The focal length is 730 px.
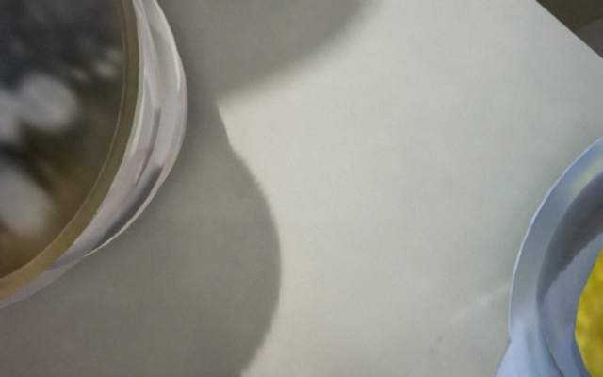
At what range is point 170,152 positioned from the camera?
7.62 inches

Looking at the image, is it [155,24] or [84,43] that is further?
[155,24]

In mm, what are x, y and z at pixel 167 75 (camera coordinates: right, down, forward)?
(-35, -30, 191)

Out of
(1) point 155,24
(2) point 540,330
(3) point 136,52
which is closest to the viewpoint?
(3) point 136,52

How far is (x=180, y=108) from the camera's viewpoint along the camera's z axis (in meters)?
0.20

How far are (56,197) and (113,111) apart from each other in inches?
0.85

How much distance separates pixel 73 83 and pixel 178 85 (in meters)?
0.05

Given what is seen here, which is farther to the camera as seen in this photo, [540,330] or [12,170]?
[540,330]

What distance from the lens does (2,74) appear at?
149mm

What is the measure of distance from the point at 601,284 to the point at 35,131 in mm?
158

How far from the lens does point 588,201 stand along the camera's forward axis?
22.4 centimetres

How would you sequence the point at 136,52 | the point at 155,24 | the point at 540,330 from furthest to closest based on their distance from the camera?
1. the point at 540,330
2. the point at 155,24
3. the point at 136,52

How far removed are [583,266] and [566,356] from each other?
0.03 meters

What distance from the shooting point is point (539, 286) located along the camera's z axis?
0.22 meters

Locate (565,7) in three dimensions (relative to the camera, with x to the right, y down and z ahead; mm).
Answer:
(293, -201, 806)

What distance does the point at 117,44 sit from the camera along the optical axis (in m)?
0.15

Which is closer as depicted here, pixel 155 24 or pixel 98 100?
pixel 98 100

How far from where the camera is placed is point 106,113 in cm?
15.0

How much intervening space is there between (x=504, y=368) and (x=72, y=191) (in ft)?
0.39

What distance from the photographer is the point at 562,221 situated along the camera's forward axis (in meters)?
0.22

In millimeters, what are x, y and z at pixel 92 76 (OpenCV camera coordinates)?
(-43, -23, 149)

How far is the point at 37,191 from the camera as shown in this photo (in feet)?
0.50

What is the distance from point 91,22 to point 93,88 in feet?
0.04
